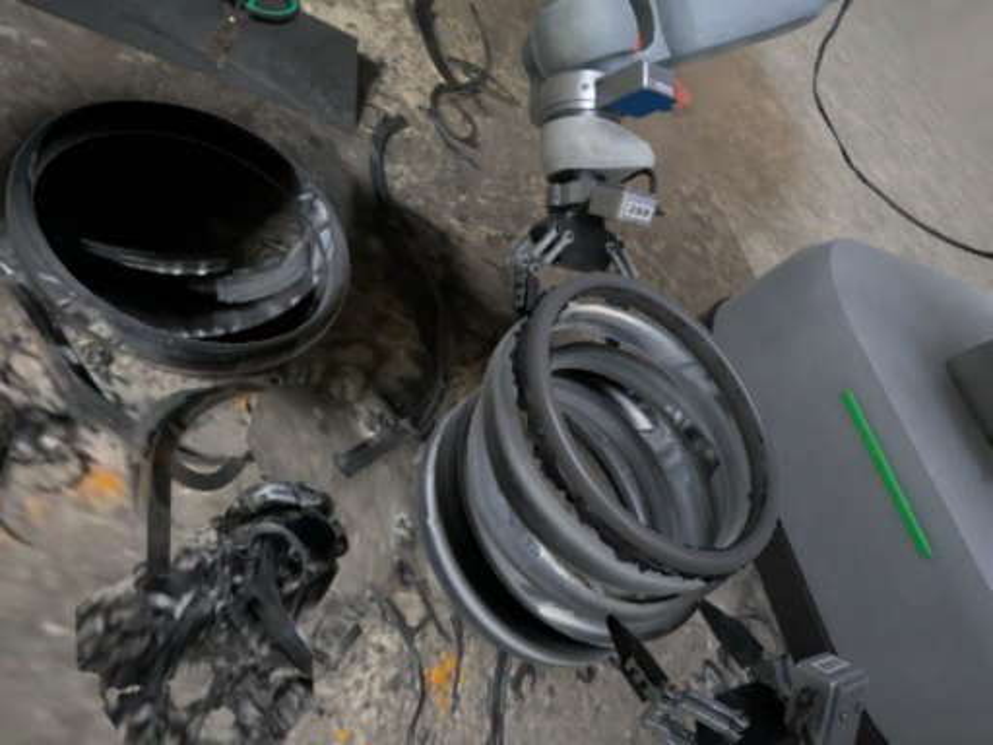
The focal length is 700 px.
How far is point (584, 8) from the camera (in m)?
0.595
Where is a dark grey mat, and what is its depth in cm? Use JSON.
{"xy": [291, 59], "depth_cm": 78.2}
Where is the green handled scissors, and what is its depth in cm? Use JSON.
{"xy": [229, 24], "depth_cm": 73.8}
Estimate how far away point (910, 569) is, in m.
0.609
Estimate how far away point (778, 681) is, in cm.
48.2
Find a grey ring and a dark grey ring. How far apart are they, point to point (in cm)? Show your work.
Grey ring: at (532, 557), depth ≈ 47.6 cm
Dark grey ring: at (629, 544), depth ≈ 45.5 cm
Difference across the image ≈ 6.4 cm
Depth difference = 47.6 - 45.5 = 2.1 cm
Distance = sqrt(difference across the image^2 + depth difference^2) = sqrt(6.4^2 + 2.1^2) = 6.7 cm
